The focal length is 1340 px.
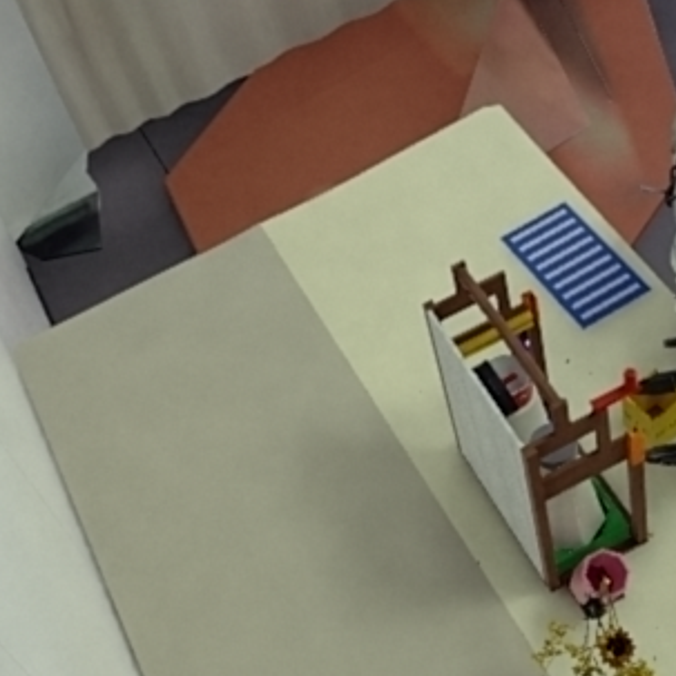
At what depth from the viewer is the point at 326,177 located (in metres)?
2.988

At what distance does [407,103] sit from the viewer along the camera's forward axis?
307.9 centimetres

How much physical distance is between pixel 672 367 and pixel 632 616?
326 mm

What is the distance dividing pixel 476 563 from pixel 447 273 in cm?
42.5

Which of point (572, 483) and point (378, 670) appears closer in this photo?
point (572, 483)

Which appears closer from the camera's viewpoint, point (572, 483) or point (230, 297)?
point (572, 483)

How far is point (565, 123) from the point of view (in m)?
2.926

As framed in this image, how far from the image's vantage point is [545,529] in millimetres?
1360

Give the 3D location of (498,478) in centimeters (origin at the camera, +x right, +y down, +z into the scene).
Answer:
(17.1, 14.9, 143.8)

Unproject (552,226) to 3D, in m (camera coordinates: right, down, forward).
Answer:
(0.284, -0.148, 1.772)

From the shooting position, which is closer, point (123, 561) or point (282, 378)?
point (123, 561)

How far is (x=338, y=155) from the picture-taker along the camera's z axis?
9.920ft

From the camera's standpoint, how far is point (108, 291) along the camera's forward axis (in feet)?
9.661

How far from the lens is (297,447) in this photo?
1647 mm

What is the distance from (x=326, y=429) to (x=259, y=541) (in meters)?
0.166

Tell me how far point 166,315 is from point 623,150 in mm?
1386

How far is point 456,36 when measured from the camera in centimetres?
318.5
